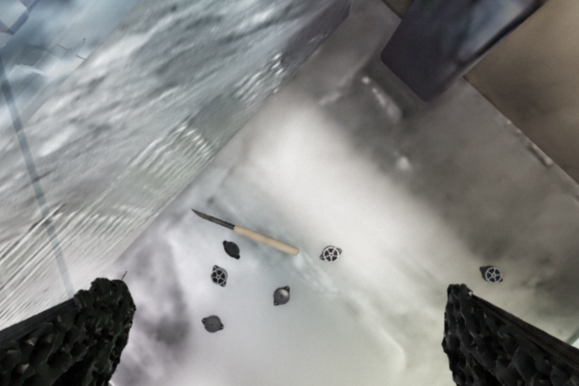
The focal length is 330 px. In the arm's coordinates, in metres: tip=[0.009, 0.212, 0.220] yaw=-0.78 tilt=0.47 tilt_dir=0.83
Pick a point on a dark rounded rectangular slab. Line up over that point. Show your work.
Dark rounded rectangular slab: at (447, 21)
Spot straight below the gripper: (295, 227)
Gap right in the image ≈ 0.130 m
Gap up in the image ≈ 0.190 m
Image right, in the arm's axes = (cos(yaw), sin(yaw)) = (cos(-0.78), sin(-0.78)) = (0.711, -0.703)
Image up, in the arm's axes = (-sin(yaw), cos(yaw)) = (0.703, 0.711)
Move = gap right × image right + gap up × image up = 0.130 × (0.711, -0.703) + 0.190 × (0.703, 0.711) = (0.226, 0.044) m
Goal = tip + move = (0.009, 0.212) + (0.226, 0.044) = (0.235, 0.256) m
Distance to move = √(0.226² + 0.044²) = 0.230 m
Lined up to begin with (within 0.02 m)? 0.230 ≥ 0.02, so no
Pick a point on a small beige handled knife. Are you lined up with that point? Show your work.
Small beige handled knife: at (289, 249)
Spot straight below the gripper: (295, 227)
Gap right in the image ≈ -0.006 m
Gap up in the image ≈ -0.023 m
Image right, in the arm's axes = (cos(yaw), sin(yaw)) = (cos(-0.78), sin(-0.78)) = (0.711, -0.703)
Image up, in the arm's axes = (-sin(yaw), cos(yaw)) = (0.703, 0.711)
Move = gap right × image right + gap up × image up = -0.006 × (0.711, -0.703) + (-0.023) × (0.703, 0.711) = (-0.020, -0.012) m
Goal = tip + move = (0.009, 0.212) + (-0.020, -0.012) = (-0.011, 0.200) m
Distance to move = √((-0.020)² + (-0.012)²) = 0.023 m
Lined up (within 0.02 m)? 0.023 ≥ 0.02, so no
